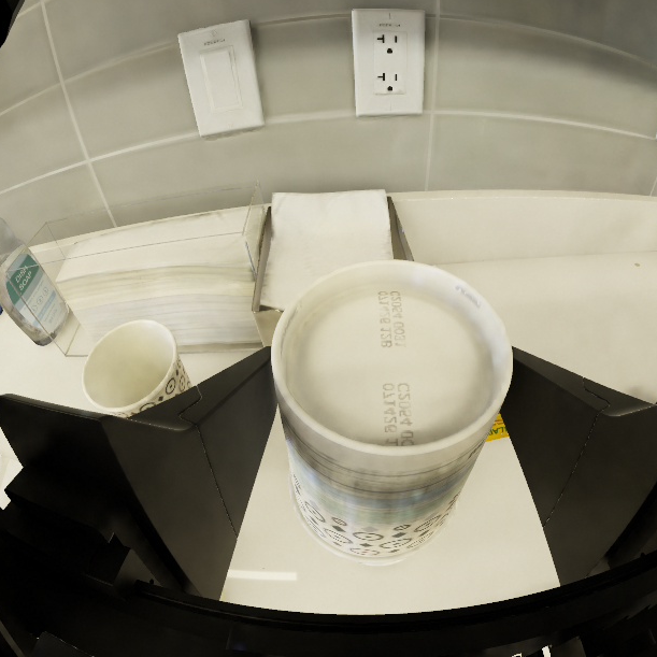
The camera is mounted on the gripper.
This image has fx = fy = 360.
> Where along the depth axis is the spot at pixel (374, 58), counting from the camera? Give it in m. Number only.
0.275
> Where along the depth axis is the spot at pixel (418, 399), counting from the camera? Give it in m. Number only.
0.085
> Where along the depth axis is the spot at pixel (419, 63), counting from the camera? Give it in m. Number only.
0.280
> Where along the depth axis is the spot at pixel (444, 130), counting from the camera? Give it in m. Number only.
0.340
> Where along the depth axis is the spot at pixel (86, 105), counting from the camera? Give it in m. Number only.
0.283
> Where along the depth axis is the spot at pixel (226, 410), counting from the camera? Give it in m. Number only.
0.073
